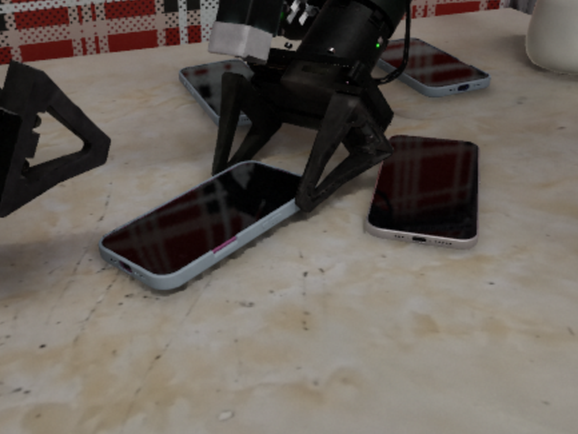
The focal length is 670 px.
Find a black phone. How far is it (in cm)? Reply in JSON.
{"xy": [425, 179], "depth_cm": 48.9}
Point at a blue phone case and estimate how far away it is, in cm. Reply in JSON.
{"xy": [439, 90], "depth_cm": 64.4}
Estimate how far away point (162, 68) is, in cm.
75.5
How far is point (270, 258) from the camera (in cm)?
42.6
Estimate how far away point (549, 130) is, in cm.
57.7
